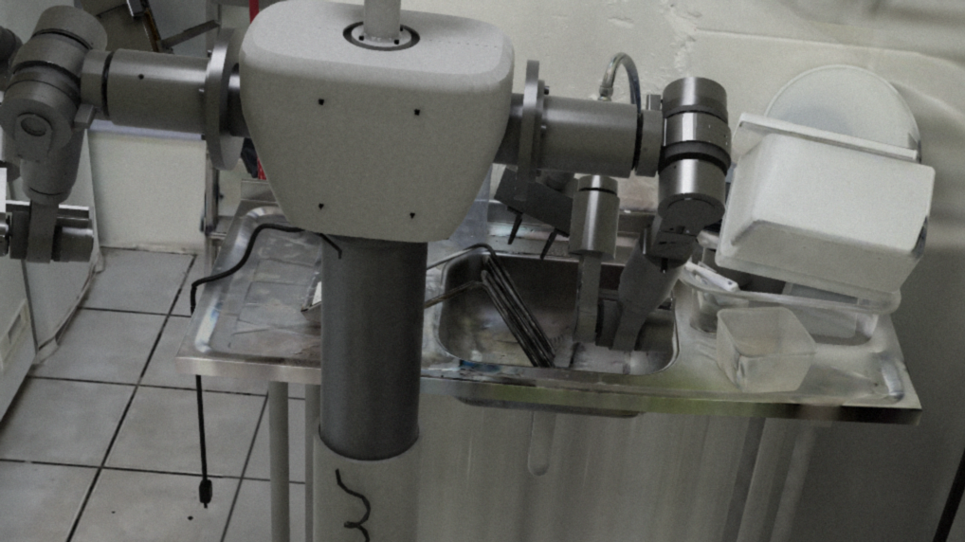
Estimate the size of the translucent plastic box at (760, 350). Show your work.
Physical span ≈ 17.0 cm
Edge pixels: (716, 350), (818, 350)
Span in the image = 818 - 716 = 102 px
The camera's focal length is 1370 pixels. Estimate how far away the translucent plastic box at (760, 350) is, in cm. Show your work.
Distance = focal length * physical span / span in the image = 1370 * 17.0 / 102 = 228.3 cm
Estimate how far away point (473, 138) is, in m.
1.619
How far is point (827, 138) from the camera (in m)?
2.208
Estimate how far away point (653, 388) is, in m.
2.191
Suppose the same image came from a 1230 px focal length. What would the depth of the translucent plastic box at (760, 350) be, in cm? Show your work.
Distance = focal length * physical span / span in the image = 1230 * 17.0 / 102 = 205.0 cm
